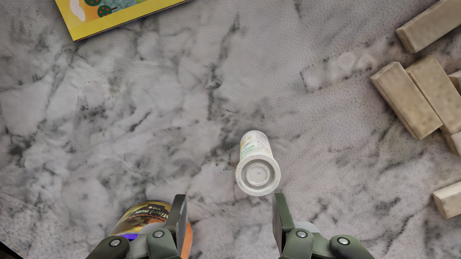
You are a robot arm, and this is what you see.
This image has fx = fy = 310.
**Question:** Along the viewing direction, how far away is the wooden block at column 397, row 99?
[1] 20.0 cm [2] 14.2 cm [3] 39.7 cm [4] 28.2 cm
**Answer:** 4

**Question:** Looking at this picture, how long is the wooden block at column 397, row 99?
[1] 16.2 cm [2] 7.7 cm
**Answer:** 2

